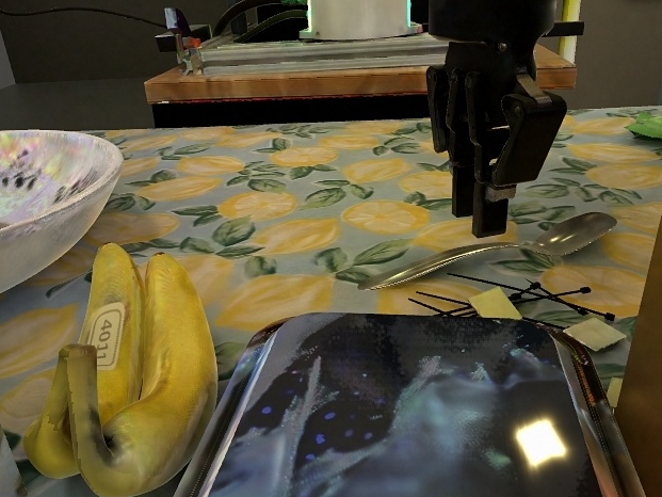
Operator: Give the depth of the black zip tie @ (607, 315) relative to the camera. Measure in millimeters.
Robot: 335
Operator: From this vantage point, how far off is the pale yellow square @ (588, 332)? Measure in millimeters.
Robot: 324
Operator: Tell me the distance from the camera to the silver spoon @ (570, 233). Measure in millimeters.
Robot: 438
Operator: Am I right that the spot at pixel (561, 285) is closer to the camera than the bananas @ (130, 451), or not?
Robot: no
Operator: Check if the spot at pixel (243, 330) is closer to camera than the spot at pixel (500, 430).
Robot: no
Operator: Compared with the spot at pixel (5, 147), is the spot at pixel (92, 191) farther from the camera?
Robot: no
Operator: From this vantage point, how far off is the spot at pixel (247, 330)? Measure in millimeters.
Robot: 360
Operator: Let me know the depth of the green packet @ (648, 126). Measure in millimeters.
Robot: 649
